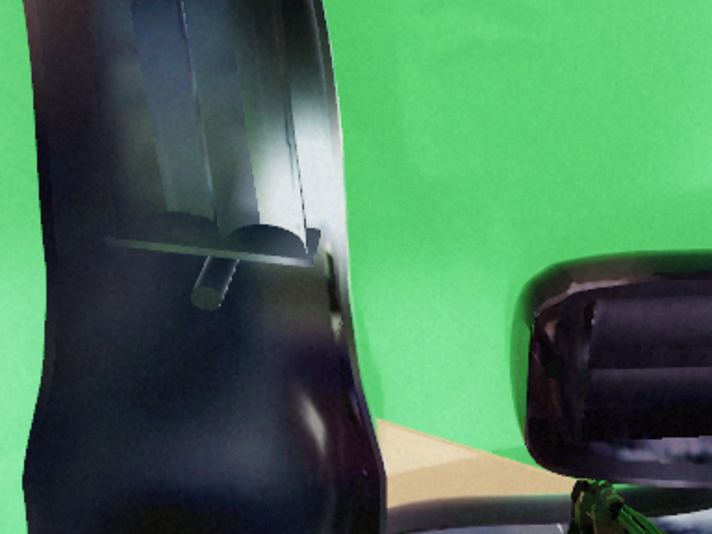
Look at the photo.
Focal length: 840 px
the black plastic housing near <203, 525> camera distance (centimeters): 16.9
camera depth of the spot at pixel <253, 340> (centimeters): 16.6
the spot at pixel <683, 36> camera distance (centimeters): 14.7
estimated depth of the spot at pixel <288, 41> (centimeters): 13.5
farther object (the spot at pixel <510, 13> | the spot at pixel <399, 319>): spot at pixel <399, 319>
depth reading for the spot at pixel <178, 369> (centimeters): 16.5
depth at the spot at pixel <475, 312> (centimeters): 17.2
